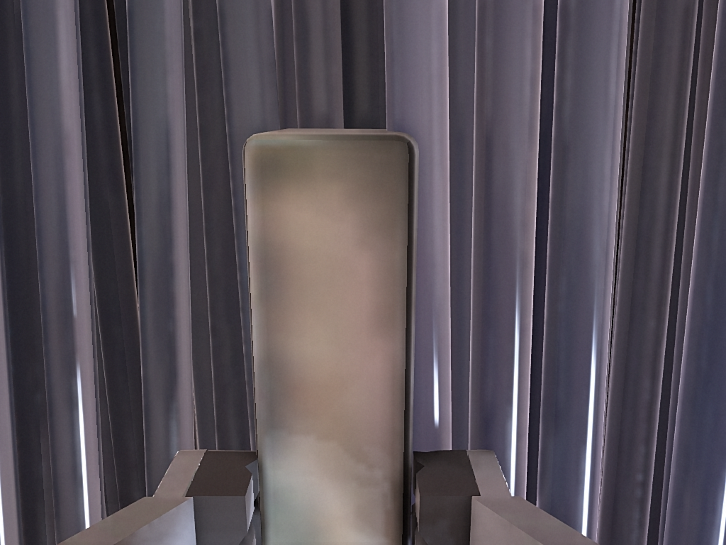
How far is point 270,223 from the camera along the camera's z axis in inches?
4.02

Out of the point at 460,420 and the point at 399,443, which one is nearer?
the point at 399,443

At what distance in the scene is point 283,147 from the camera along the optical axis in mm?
99

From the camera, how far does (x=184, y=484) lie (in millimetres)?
106

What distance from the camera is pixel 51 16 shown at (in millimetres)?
118

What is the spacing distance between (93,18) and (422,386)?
11.4 cm

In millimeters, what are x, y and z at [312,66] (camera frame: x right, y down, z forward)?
(-10, -40, 129)

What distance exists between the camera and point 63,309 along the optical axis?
0.131 meters

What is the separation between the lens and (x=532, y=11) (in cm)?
9.8

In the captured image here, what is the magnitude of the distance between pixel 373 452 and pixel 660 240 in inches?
2.78

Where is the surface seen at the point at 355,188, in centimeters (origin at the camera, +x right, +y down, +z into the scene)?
(-0.1, -1.3, 9.9)

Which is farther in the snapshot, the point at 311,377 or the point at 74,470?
the point at 74,470

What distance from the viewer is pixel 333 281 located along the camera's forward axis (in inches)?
4.05

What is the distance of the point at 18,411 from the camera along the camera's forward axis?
145mm

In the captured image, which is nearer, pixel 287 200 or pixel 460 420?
pixel 287 200

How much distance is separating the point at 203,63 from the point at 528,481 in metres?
0.116

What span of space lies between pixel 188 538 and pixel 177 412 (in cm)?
4.0
